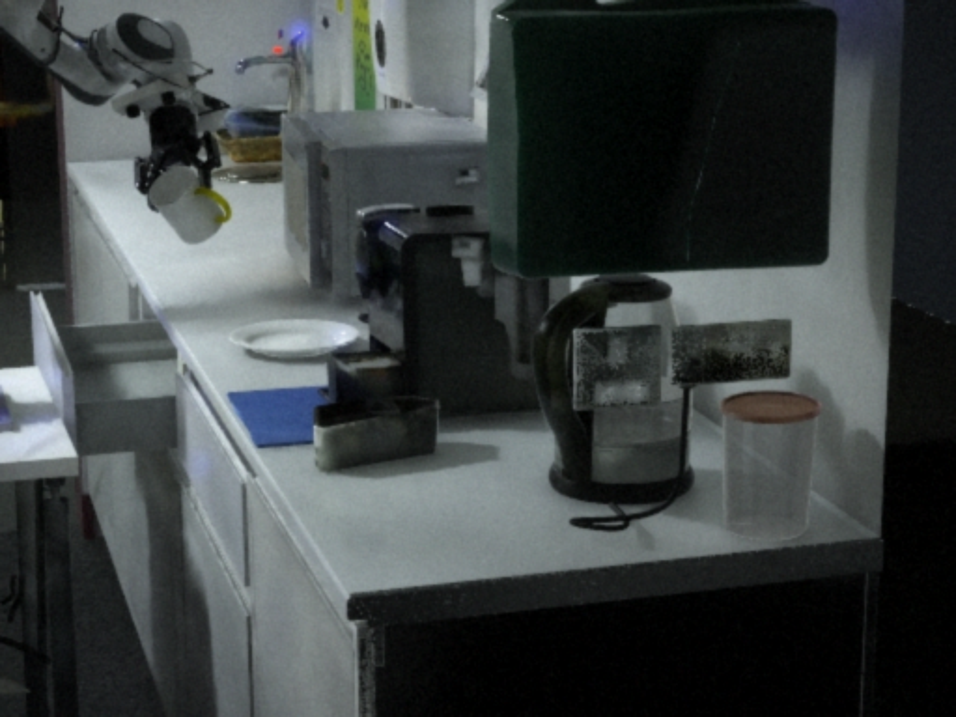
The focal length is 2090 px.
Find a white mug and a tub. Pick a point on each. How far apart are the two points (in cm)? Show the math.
White mug: at (200, 213), depth ≈ 327.6 cm
Tub: at (753, 510), depth ≈ 219.6 cm
Offset across the image ≈ 82.1 cm
Depth offset = 327.6 - 219.6 = 108.0 cm
Total distance = sqrt(offset across the image^2 + depth offset^2) = sqrt(82.1^2 + 108.0^2) = 135.7 cm
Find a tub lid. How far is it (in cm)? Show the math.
Pixel: (790, 407)
Edges: (719, 407), (821, 407)
Size in the image = 821 - 719 = 102 px
Physical size ≈ 10.6 cm
Depth = focal length * physical size / size in the image = 2090 * 10.6 / 102 = 217.2 cm
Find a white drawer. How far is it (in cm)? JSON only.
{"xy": [215, 486], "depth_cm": 288.4}
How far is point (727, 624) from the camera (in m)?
2.177
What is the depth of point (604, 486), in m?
2.324
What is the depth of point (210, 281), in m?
3.490
